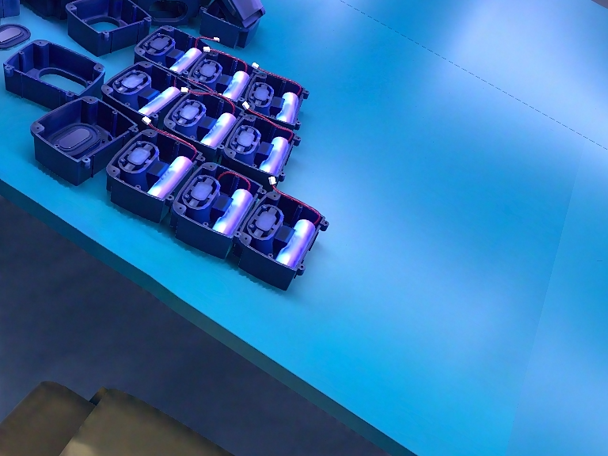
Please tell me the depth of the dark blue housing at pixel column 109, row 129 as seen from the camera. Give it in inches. 22.0 inches
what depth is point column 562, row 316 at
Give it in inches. 23.1 inches
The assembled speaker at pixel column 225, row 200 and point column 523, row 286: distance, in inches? 12.4 inches
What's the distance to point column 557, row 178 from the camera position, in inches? 29.8 inches
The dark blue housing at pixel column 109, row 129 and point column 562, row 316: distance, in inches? 18.8 inches
